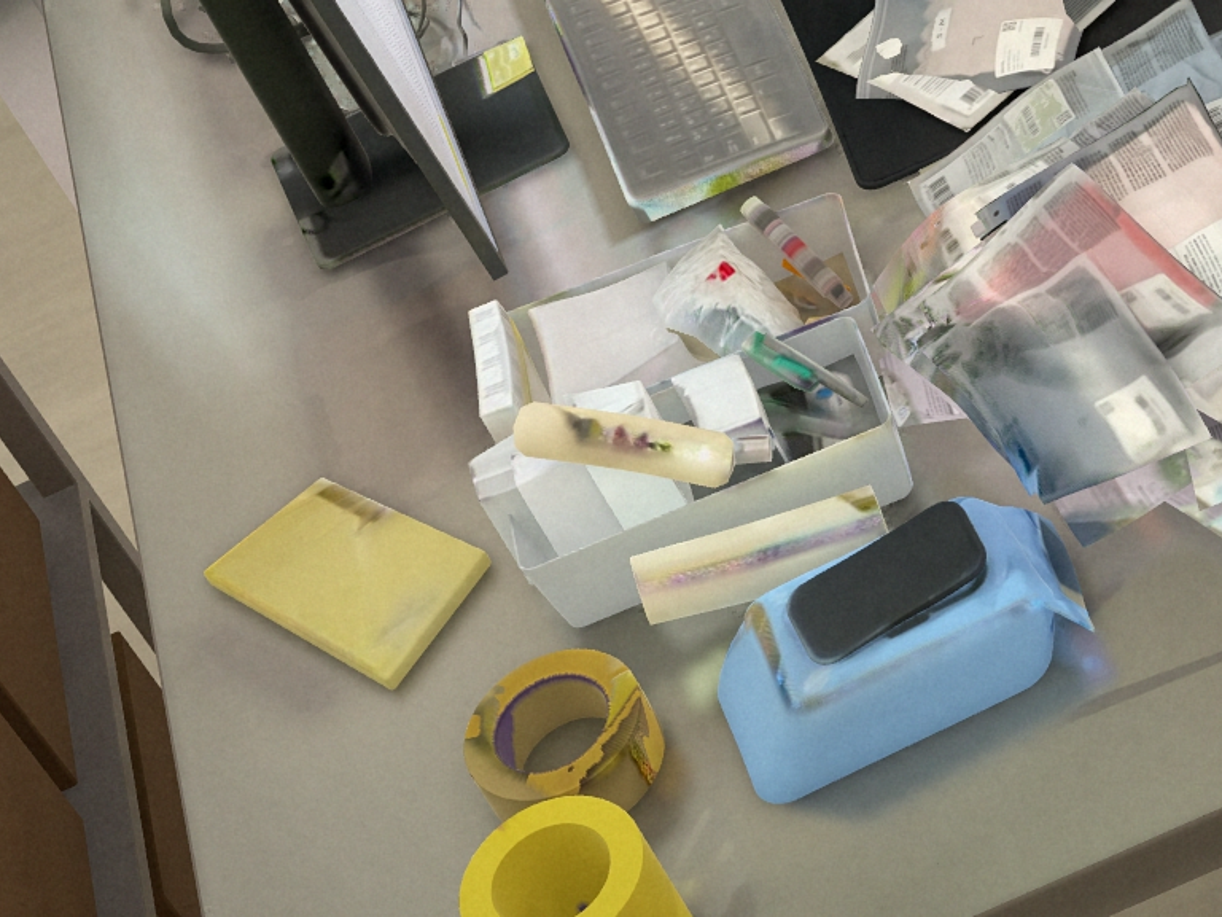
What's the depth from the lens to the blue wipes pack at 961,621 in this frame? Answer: About 2.44 metres
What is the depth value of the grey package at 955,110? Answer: About 2.83 metres
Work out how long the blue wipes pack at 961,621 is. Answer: About 0.24 metres
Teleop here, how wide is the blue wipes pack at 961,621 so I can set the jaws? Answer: About 0.13 metres
